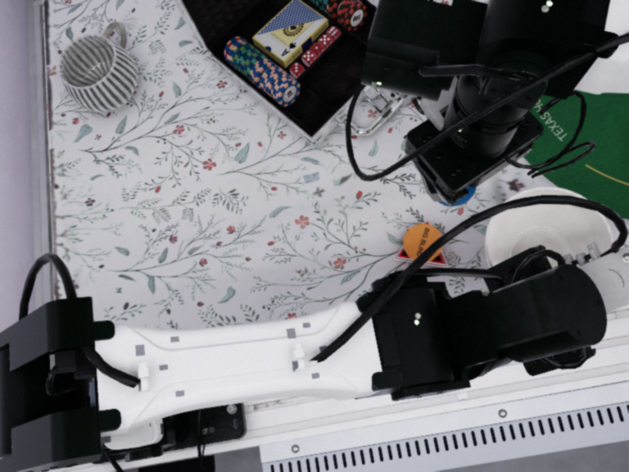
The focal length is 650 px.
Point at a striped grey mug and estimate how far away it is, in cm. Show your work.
Location: (103, 67)
Opposite edges: (85, 35), (117, 108)
Apparent size = √((117 - 85)² + (108 - 35)²) = 80 px
Actual size ≈ 10.9 cm
Depth = focal length × actual size / apparent size = 650 × 10.9 / 80 = 88.6 cm
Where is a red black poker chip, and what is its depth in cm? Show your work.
Location: (356, 15)
Opposite edges: (349, 30), (362, 4)
Apparent size = √((362 - 349)² + (30 - 4)²) = 29 px
Actual size ≈ 3.9 cm
Depth = focal length × actual size / apparent size = 650 × 3.9 / 29 = 87.4 cm
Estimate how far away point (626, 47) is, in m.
0.36
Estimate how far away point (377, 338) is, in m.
0.43
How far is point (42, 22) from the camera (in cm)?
106.1
